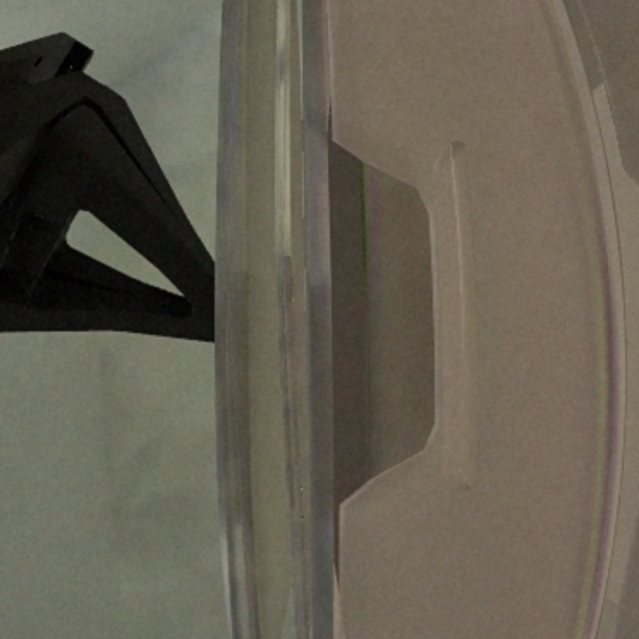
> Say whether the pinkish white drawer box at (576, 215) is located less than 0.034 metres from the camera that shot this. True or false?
false
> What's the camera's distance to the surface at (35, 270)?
Maybe 11.2 centimetres.
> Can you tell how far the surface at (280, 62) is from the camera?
I'd say 7.2 centimetres.
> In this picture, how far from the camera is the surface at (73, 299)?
That's 12.3 centimetres.
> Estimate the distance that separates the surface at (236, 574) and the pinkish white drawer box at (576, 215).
My estimate is 8.8 centimetres.
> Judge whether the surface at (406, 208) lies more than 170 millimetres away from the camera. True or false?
false
